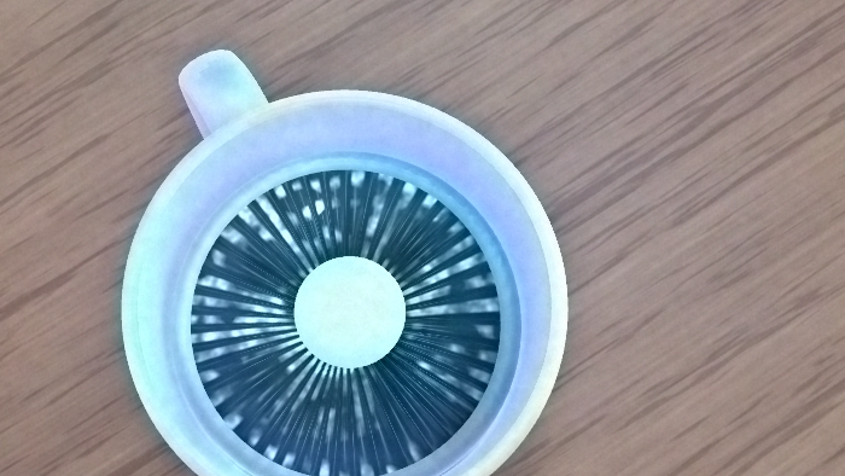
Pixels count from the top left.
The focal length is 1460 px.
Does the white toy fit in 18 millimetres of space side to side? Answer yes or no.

No

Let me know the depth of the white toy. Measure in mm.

167 millimetres

